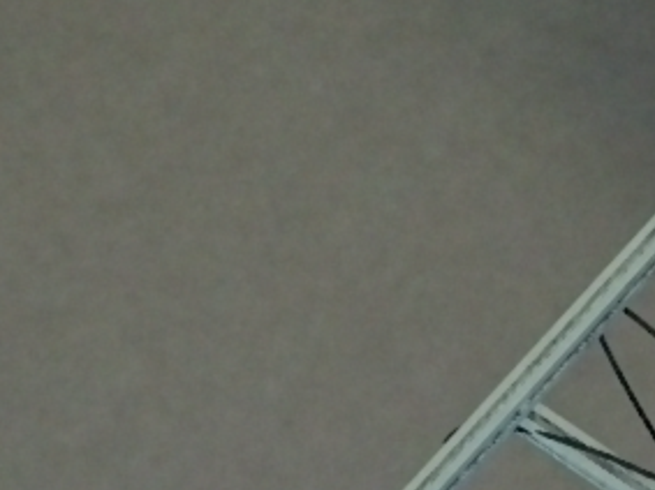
camera range to the surface at (31, 262)	17.9 feet
the surface at (475, 54) depth from viewpoint	17.8 feet
nearer the camera, the surface at (570, 340) or the surface at (535, 130)	the surface at (570, 340)
true distance the surface at (61, 401) to the surface at (475, 54)	1.4 feet
point-to-point distance the surface at (359, 262)–the surface at (535, 130)	0.6 feet
d(the surface at (31, 262), the surface at (406, 380))	1.1 feet
camera-to-surface at (359, 262) distance	17.6 feet
